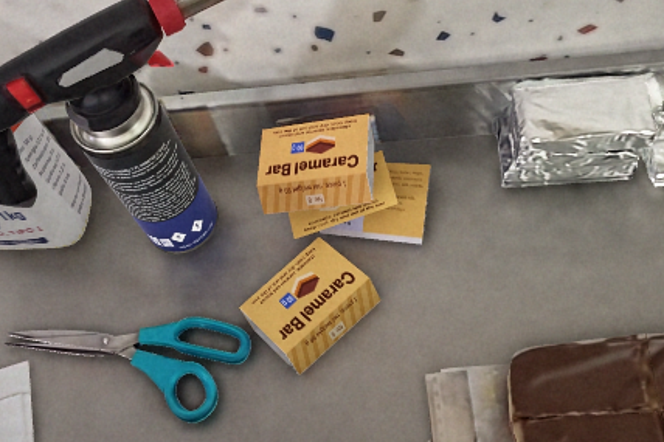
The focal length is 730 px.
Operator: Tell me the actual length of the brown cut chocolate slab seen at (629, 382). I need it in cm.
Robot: approximately 10.4 cm
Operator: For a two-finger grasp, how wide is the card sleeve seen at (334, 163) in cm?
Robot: approximately 9.7 cm
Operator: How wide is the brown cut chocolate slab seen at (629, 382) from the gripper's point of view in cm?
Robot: approximately 5.5 cm
